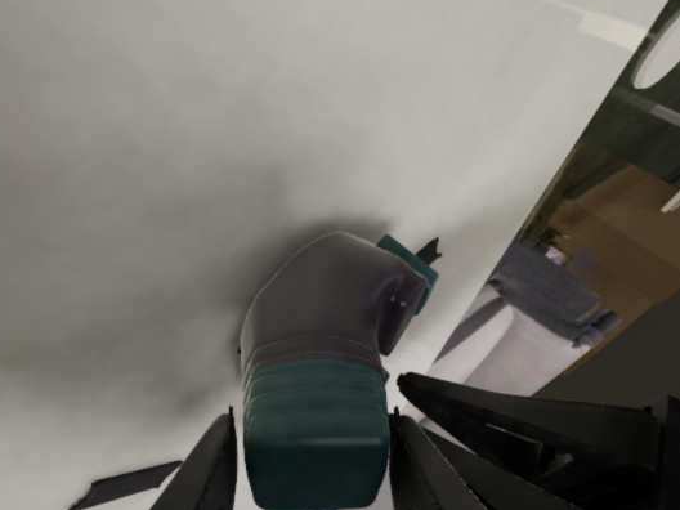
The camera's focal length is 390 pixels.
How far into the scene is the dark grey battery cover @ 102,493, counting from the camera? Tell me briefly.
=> It's about 16.6 cm away.
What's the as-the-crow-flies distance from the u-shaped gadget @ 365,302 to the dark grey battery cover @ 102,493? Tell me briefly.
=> Somewhere around 15.7 cm.
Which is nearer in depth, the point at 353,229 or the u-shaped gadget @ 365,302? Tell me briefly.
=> The closer one is the u-shaped gadget @ 365,302.
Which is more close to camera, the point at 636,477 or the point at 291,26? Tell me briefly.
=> The point at 291,26 is closest.
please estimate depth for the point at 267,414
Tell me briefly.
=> 7.9 cm, roughly.
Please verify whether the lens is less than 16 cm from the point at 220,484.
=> yes
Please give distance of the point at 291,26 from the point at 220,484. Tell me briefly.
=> That's roughly 9.5 cm.
